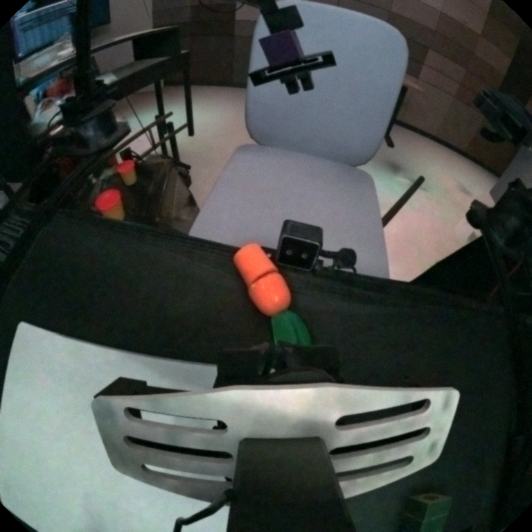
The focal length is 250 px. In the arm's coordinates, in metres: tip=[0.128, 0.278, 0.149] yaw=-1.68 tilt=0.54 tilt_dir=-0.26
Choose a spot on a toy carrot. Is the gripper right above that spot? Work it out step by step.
Toy carrot: pixel (264, 294)
Going straight down, the gripper lands at: (266, 361)
Error right in the image ≈ -0.004 m
Error up in the image ≈ 0.059 m
Image right, in the arm's axes = (cos(yaw), sin(yaw)) = (cos(-1.68), sin(-1.68)) = (-0.109, -0.994)
Image up, in the arm's axes = (-sin(yaw), cos(yaw)) = (0.994, -0.109)
Move = error right × image right + error up × image up = -0.004 × (-0.109, -0.994) + 0.059 × (0.994, -0.109) = (0.059, -0.002) m
Goal = tip + move = (0.128, 0.278) + (0.059, -0.002) = (0.187, 0.276) m
Length of the move = √(0.059² + (-0.002)²) = 0.059 m
Lined up (within 0.02 m)? 0.059 ≥ 0.02, so no
